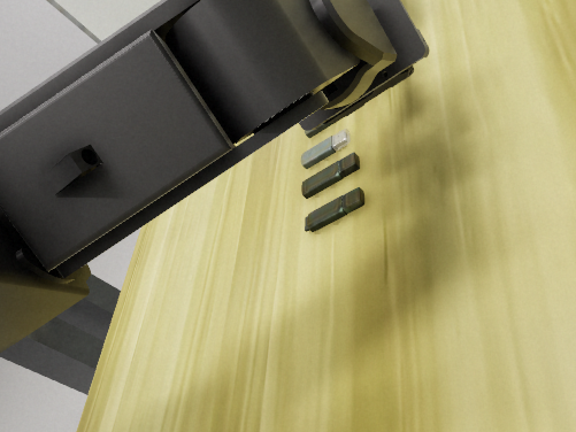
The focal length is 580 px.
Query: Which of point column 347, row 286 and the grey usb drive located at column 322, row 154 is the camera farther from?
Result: The grey usb drive located at column 322, row 154
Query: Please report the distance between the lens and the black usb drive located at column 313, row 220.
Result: 48.6 cm
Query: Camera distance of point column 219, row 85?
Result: 25.8 cm
